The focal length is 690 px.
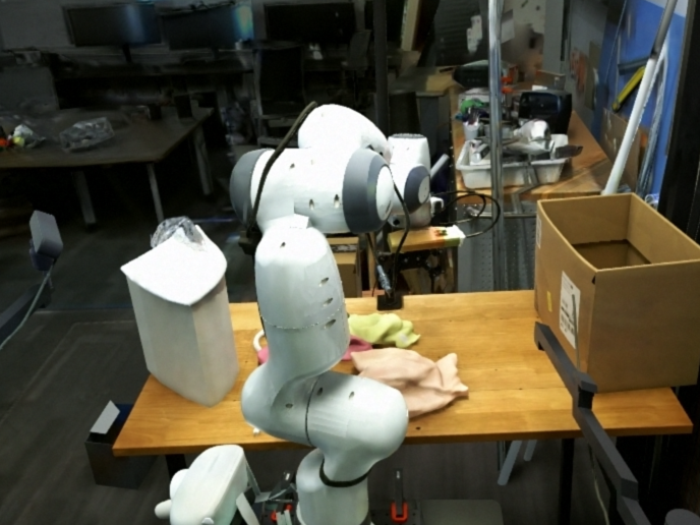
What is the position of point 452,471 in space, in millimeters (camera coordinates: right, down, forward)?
(380, 774, 2558)

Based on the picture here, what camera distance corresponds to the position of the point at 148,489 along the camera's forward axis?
2.600 m

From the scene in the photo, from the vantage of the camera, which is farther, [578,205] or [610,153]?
[610,153]

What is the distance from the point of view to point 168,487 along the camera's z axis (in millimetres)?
2601

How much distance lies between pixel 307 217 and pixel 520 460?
2023 millimetres

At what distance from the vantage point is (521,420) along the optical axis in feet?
4.742

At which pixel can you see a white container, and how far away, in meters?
(177, 264), 1.560 meters

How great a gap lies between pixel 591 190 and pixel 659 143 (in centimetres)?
28.4

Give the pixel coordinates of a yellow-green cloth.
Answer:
[370, 324]

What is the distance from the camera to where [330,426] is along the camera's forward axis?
94.7cm

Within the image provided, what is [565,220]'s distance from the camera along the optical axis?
5.691 ft

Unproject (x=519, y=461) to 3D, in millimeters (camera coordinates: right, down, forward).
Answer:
(636, 746, 2577)

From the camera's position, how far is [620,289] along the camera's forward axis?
1.386 m

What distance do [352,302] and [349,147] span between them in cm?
108.6

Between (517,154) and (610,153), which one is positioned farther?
(610,153)

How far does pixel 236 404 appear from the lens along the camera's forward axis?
5.146ft

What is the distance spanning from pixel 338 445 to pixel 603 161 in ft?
6.811

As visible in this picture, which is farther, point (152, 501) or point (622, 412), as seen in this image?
point (152, 501)

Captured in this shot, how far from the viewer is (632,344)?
4.756 ft
